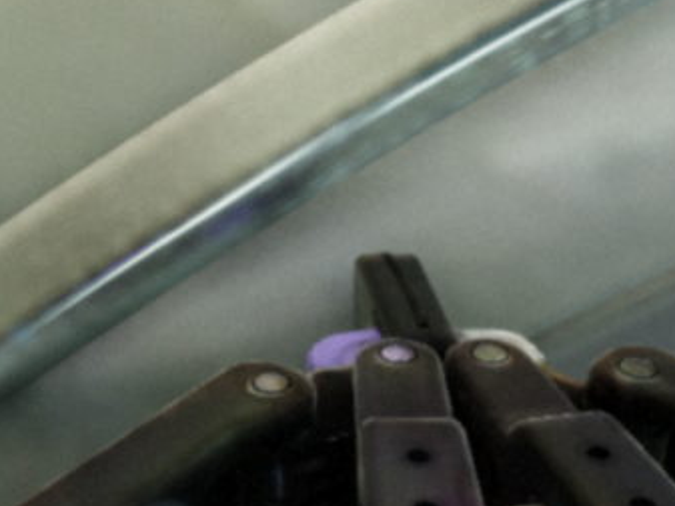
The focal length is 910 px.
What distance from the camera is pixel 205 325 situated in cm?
18.4

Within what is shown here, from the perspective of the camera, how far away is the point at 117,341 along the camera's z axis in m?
0.18

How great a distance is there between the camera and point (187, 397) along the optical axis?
0.12 meters

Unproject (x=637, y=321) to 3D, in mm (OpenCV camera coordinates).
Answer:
(61, 14, 192)

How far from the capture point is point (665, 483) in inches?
3.79

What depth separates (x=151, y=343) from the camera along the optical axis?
182mm

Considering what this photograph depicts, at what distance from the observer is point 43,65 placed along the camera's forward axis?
241 millimetres

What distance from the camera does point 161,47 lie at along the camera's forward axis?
0.24 m

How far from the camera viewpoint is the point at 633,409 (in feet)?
0.40

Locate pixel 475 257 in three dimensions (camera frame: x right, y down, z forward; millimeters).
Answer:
(28, 1, 193)

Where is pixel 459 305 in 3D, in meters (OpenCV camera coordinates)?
(0.024, 0.011, 0.185)

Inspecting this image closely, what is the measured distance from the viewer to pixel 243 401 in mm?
116
